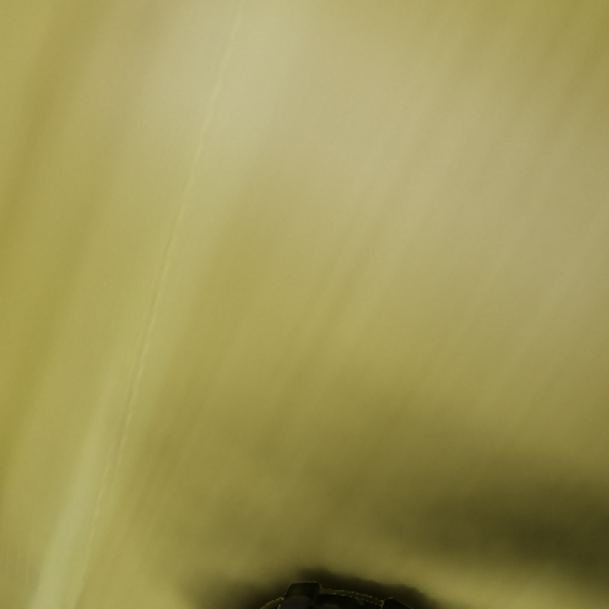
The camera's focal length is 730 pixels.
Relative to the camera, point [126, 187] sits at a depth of 139 millimeters.
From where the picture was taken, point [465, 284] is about 124 millimeters away.
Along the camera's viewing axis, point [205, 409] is 149 millimeters out.
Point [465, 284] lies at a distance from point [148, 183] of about 62 millimeters.
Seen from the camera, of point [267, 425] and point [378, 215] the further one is point [267, 425].
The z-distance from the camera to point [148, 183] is 137 millimeters.
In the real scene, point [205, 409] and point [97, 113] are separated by 64 millimeters, point to point.
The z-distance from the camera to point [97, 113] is 136 millimeters.
